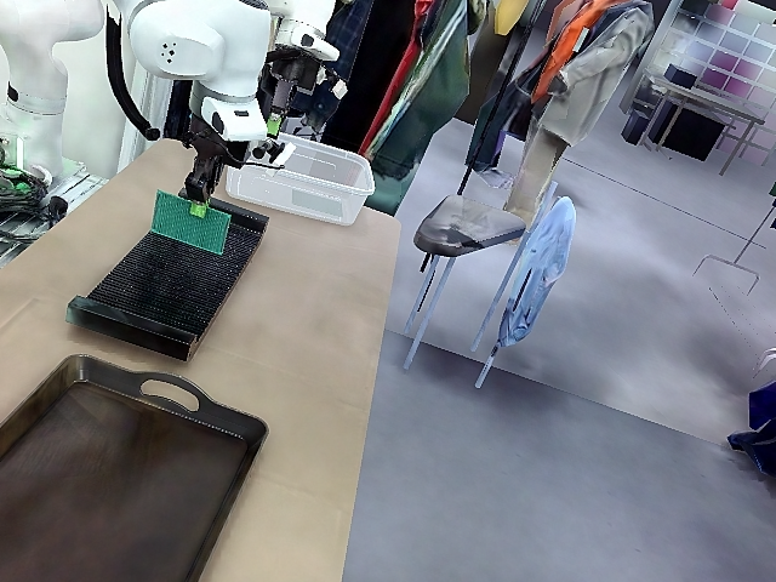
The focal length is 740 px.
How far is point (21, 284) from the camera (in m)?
1.114
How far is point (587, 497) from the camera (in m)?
2.593
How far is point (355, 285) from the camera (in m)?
1.454
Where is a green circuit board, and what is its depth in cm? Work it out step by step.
Location: (171, 206)
Edge pixels: (154, 210), (226, 235)
Size in pixels = √((226 - 154)² + (235 - 210)²) = 76 px
Physical size ≈ 12.0 cm
Depth = focal length × physical size / size in pixels = 740 × 12.0 / 76 = 116.8 cm
